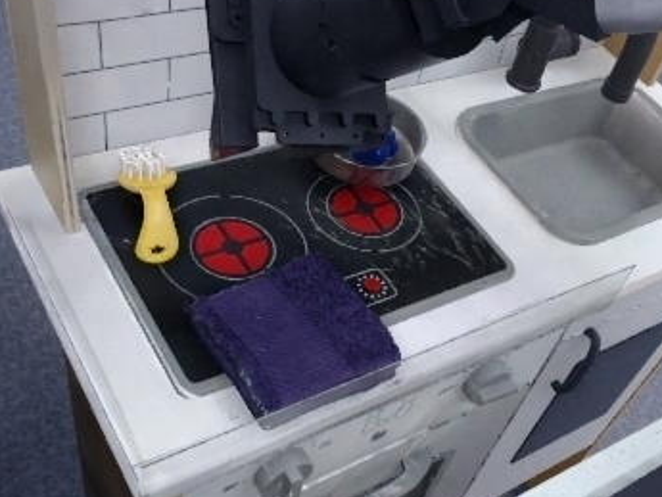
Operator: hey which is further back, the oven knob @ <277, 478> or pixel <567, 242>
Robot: Farther: pixel <567, 242>
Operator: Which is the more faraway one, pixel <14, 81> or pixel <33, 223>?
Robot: Pixel <14, 81>, by depth.
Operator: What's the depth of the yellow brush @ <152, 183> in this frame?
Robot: About 0.601 m from the camera.
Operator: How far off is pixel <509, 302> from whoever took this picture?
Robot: Maybe 0.611 m.
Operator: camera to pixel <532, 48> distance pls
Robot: Its depth is about 0.779 m.
